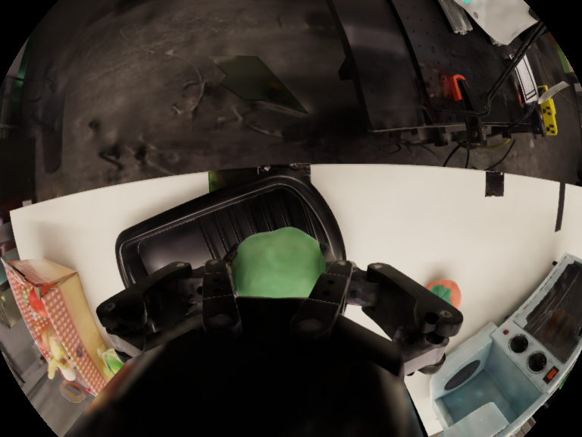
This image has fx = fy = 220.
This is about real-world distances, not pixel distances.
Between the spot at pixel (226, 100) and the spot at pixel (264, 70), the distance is 22.6 cm.
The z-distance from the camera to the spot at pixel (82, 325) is 21.2 cm.
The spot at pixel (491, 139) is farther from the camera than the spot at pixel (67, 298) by 71.1 cm.
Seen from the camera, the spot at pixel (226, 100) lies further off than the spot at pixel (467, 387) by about 63.0 cm.
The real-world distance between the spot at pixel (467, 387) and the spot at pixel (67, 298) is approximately 73.3 cm.
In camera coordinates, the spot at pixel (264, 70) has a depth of 83.8 cm.
